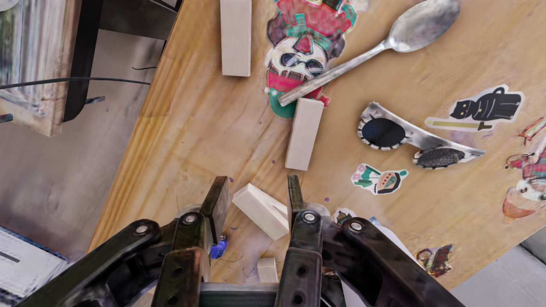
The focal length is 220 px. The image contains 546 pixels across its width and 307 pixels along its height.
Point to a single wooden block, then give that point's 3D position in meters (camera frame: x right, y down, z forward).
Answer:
(266, 275), at (-0.009, 0.173, 0.307)

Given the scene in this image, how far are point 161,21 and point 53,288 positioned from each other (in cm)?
93.0

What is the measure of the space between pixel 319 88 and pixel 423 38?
0.324 ft

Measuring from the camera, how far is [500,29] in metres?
0.20

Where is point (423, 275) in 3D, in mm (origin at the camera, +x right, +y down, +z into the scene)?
(48, 39, 69)

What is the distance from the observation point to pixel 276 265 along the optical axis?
320mm

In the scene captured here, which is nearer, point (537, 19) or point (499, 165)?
point (537, 19)

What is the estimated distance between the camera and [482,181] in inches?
10.26

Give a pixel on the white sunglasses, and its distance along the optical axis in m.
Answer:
[376,132], 0.224 m

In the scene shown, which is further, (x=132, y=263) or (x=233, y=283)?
(x=233, y=283)

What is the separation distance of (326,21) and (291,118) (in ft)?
0.31

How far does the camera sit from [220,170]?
0.26 metres

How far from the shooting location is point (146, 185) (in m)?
0.27

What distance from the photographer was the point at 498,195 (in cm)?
26.8

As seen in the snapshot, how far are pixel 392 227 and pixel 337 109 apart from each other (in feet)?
0.60

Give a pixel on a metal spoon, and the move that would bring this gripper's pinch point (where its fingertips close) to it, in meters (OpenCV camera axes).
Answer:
(429,14), offset (0.144, -0.140, 0.043)

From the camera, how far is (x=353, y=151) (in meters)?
0.25

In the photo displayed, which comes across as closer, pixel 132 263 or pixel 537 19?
pixel 132 263

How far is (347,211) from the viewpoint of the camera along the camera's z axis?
280 mm

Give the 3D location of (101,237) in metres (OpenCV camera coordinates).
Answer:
(-0.239, 0.117, 0.301)
